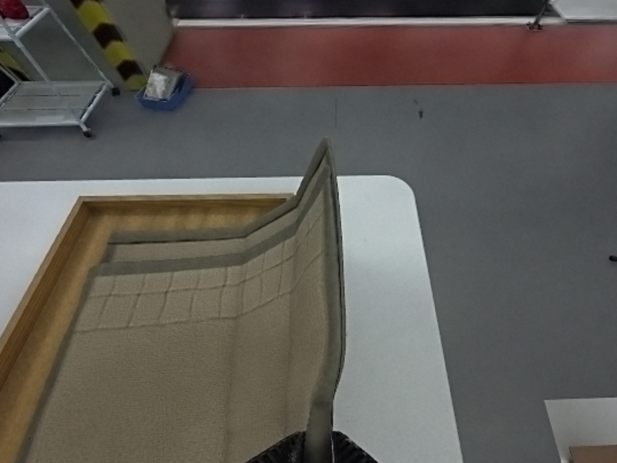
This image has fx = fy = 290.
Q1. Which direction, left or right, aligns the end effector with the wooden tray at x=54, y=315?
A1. left

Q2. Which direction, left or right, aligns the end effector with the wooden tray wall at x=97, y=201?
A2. left

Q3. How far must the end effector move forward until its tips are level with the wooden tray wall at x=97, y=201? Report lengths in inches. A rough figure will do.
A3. 10

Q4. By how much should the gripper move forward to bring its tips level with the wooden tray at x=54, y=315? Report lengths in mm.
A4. 176

